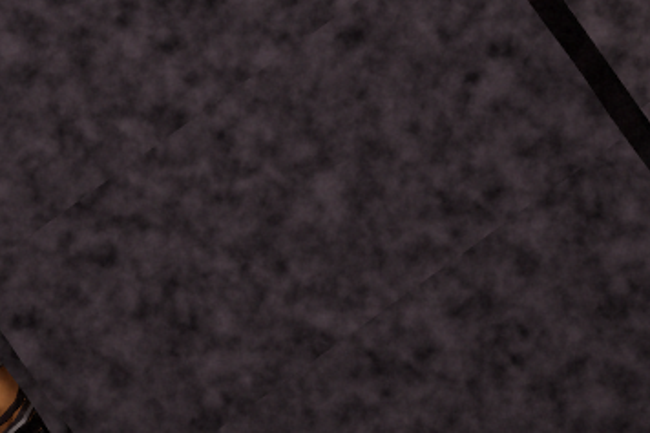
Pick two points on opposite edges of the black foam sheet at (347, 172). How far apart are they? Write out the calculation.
Actual size ≈ 19.1 cm
Edges: (42, 389), (549, 30)
Apparent size = √((549 − 42)² + (389 − 30)²) = 621 px
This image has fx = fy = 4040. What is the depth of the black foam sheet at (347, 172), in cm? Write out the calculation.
Distance from the camera = focal length × actual size ÷ apparent size = 4040 × 19.1 ÷ 621 = 124.3 cm
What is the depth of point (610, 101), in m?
1.420
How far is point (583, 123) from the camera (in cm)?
124.2
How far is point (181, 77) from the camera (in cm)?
124.0
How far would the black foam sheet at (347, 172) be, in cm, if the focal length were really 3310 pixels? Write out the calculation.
Distance from the camera = focal length × actual size ÷ apparent size = 3310 × 19.1 ÷ 621 = 101.8 cm
